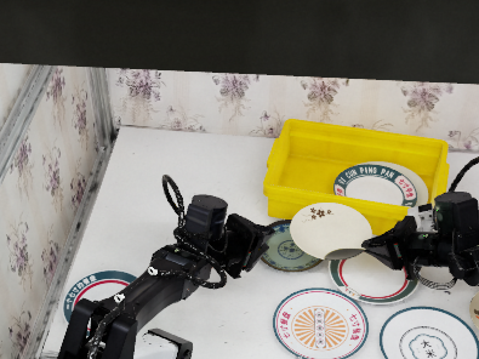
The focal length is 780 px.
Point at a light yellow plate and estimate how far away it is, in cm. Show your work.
Position in the image: (321, 237)
Edges: (289, 231), (371, 231)
Span in the image = 371 − 289 = 82 px
Physical span ≈ 15.5 cm
Depth = focal length × physical span / span in the image = 780 × 15.5 / 82 = 147.4 cm
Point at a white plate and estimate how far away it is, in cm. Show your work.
Position in the image: (328, 319)
Edges: (272, 325), (368, 325)
Span in the image = 368 − 272 = 96 px
Physical span ≈ 18.3 cm
Depth = focal length × physical span / span in the image = 780 × 18.3 / 96 = 148.7 cm
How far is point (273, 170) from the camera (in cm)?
169.9
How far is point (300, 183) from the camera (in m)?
1.798
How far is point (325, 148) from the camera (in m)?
1.825
